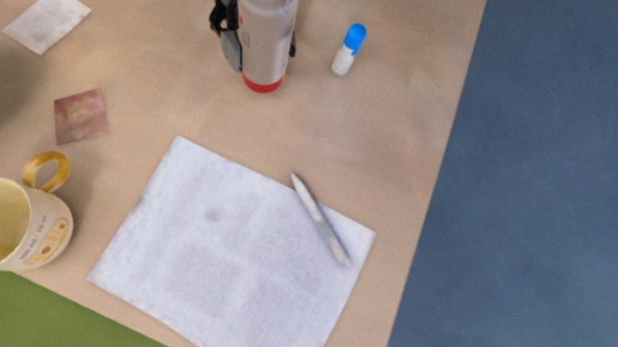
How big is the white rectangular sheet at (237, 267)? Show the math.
Actual span ≈ 29.1 cm
Opposite edges: (131, 211), (337, 319)
Span in pixels = √((337 - 131)² + (319 - 211)²) = 233 px
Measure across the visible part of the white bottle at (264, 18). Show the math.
Actual span ≈ 5.9 cm
Opposite edges: (238, 18), (295, 18)
Span in pixels = 295 - 238 = 57 px
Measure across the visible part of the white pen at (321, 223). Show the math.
Actual span ≈ 13.6 cm
Opposite edges: (291, 173), (347, 266)
Span in pixels = √((347 - 291)² + (266 - 173)²) = 109 px
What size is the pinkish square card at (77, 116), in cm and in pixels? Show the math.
Actual span ≈ 6.8 cm
Opposite edges: (55, 122), (104, 110)
Span in pixels = √((104 - 55)² + (122 - 110)²) = 50 px
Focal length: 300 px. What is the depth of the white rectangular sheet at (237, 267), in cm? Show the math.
Depth = focal length · actual span / span in pixels = 300 · 29.1 / 233 = 37.5 cm
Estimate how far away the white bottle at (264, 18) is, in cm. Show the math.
Depth = focal length · actual span / span in pixels = 300 · 5.9 / 57 = 31.1 cm
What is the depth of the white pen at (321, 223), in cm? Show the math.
Depth = focal length · actual span / span in pixels = 300 · 13.6 / 109 = 37.4 cm
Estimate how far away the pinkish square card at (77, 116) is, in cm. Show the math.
Depth = focal length · actual span / span in pixels = 300 · 6.8 / 50 = 40.8 cm
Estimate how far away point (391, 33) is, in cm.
49.1
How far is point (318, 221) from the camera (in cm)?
38.3
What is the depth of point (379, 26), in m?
0.494
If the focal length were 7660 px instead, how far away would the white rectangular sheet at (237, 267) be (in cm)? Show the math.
Depth = focal length · actual span / span in pixels = 7660 · 29.1 / 233 = 956.7 cm
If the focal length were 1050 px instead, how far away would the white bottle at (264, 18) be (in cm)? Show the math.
Depth = focal length · actual span / span in pixels = 1050 · 5.9 / 57 = 108.7 cm
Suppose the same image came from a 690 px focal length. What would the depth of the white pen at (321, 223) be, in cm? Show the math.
Depth = focal length · actual span / span in pixels = 690 · 13.6 / 109 = 86.1 cm
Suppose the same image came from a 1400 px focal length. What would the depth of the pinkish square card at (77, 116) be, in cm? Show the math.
Depth = focal length · actual span / span in pixels = 1400 · 6.8 / 50 = 190.4 cm
